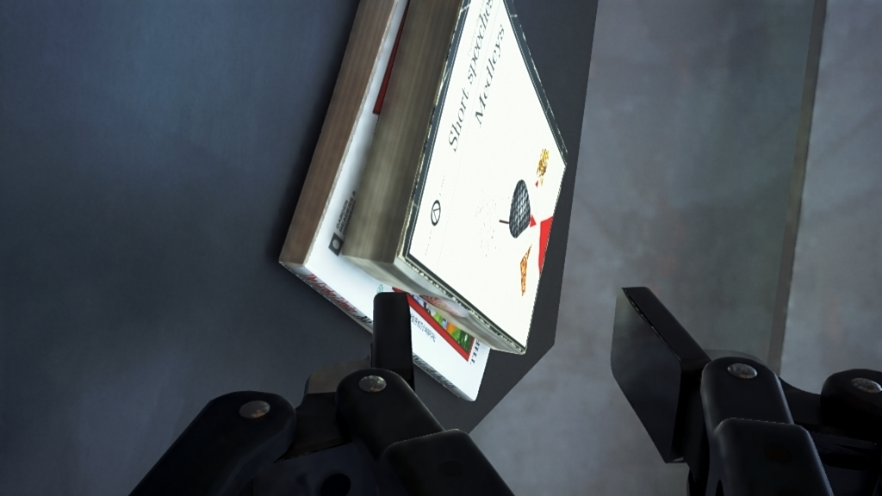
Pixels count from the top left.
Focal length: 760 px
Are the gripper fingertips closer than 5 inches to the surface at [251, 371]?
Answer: Yes.
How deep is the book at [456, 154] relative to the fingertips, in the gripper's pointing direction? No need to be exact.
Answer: The book at [456, 154] is 3 inches ahead.
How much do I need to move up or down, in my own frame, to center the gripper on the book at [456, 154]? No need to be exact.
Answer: You need 1 inch up.
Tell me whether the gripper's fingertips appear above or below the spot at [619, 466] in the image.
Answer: The gripper's fingertips appear above the spot at [619, 466] in the image.
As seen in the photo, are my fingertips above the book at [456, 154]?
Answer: No.
